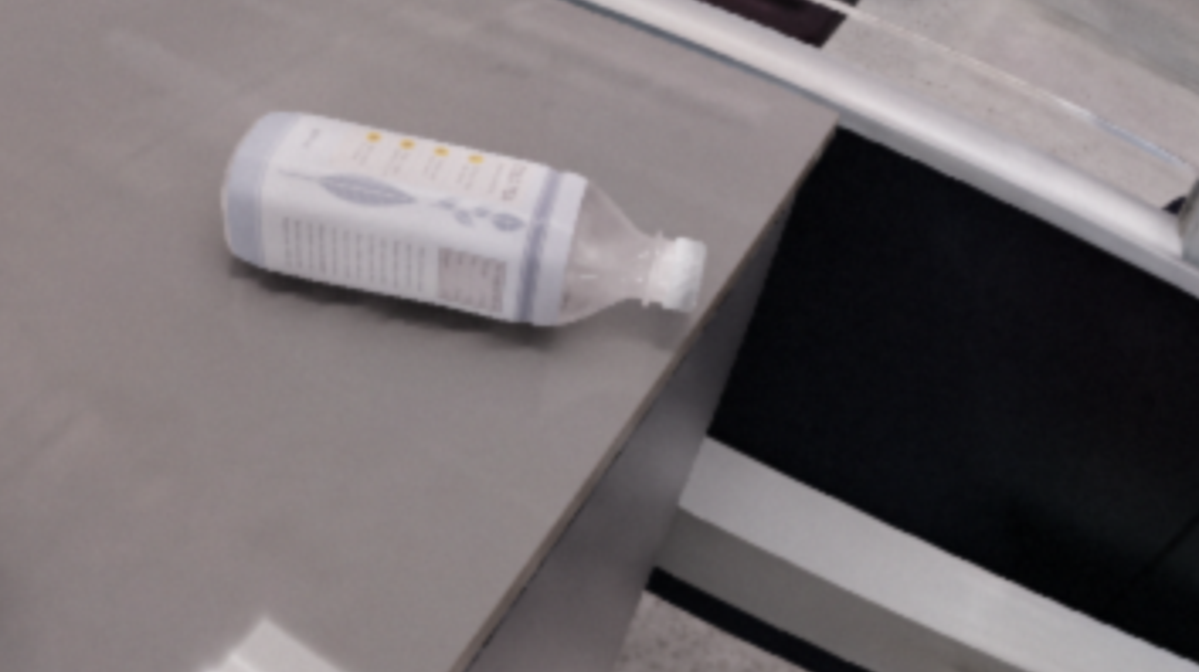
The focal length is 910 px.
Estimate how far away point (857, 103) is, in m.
0.590
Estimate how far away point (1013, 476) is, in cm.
71.2
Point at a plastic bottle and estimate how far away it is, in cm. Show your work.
Pixel: (310, 218)
Edge pixels: (224, 179), (672, 272)
Apparent size = sqrt((672 - 224)^2 + (272 - 179)^2) = 458 px
Real size: about 18.9 cm
Distance from the camera = focal length * real size / apparent size = 910 * 18.9 / 458 = 37.6 cm
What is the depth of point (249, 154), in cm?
34.2
